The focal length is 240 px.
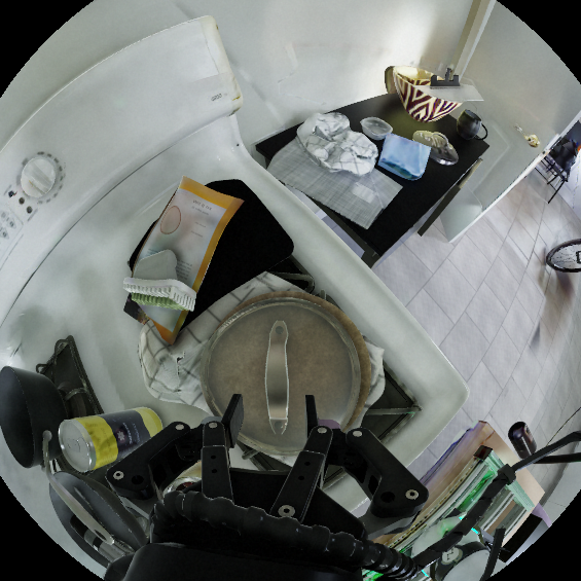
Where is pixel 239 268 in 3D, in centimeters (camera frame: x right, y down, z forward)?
(-6.3, -2.6, 28.9)

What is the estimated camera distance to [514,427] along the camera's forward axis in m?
0.395

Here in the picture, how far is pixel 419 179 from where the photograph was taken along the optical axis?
56.5 centimetres

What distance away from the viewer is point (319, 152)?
1.792 ft

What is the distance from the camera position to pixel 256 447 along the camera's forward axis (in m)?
0.206

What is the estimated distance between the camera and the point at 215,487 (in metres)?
0.068

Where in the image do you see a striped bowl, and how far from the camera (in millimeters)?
[407,77], 599 millimeters

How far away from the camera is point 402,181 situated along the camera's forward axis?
22.08 inches

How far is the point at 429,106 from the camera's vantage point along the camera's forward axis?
53.6 centimetres

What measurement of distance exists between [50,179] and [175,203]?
0.177m

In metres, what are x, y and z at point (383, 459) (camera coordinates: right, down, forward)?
(0.042, 0.077, 0.086)

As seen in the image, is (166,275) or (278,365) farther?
(166,275)

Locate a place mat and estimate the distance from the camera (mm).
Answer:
[299,169], 569 mm

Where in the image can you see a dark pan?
(50,397)

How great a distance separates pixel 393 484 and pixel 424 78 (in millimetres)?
1163

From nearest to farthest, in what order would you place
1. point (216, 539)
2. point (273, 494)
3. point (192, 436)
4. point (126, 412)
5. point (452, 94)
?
point (216, 539)
point (273, 494)
point (192, 436)
point (126, 412)
point (452, 94)

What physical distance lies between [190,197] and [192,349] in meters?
0.174

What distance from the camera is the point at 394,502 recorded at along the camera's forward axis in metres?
0.060

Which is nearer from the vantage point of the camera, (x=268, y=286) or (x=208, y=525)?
(x=208, y=525)

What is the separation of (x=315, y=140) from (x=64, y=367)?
791mm
